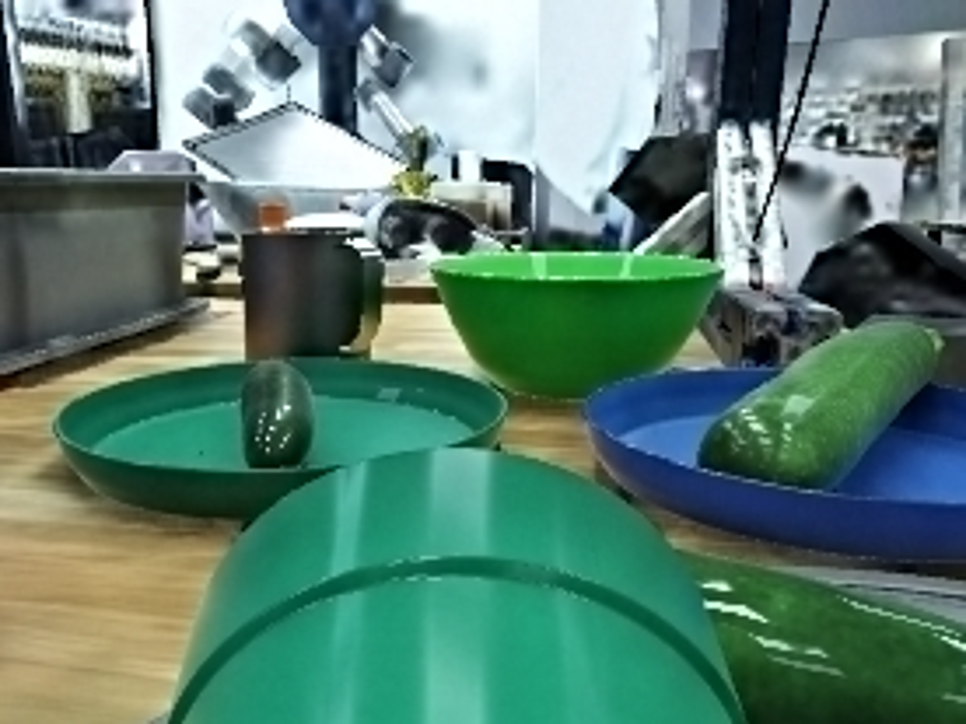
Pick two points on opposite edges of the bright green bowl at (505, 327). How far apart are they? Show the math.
Real span ≈ 12.0 cm
Opposite edges: (455, 327), (695, 327)
Span in the image = 695 − 455 = 240 px
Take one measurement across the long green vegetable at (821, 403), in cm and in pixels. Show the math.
Real span ≈ 3.8 cm
Opposite edges: (787, 369), (867, 449)
Span in the image = √((867 − 787)² + (449 − 369)²) = 113 px
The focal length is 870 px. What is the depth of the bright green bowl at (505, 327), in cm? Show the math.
Depth = focal length × real span / span in the image = 870 × 12.0 / 240 = 43.5 cm
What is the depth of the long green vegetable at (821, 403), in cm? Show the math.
Depth = focal length × real span / span in the image = 870 × 3.8 / 113 = 29.3 cm
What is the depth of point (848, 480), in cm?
32.3
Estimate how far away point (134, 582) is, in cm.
25.1
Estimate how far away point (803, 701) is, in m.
0.15
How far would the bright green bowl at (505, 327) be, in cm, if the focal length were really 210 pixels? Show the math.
Depth = focal length × real span / span in the image = 210 × 12.0 / 240 = 10.5 cm
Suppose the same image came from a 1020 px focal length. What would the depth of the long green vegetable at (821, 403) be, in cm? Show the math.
Depth = focal length × real span / span in the image = 1020 × 3.8 / 113 = 34.3 cm
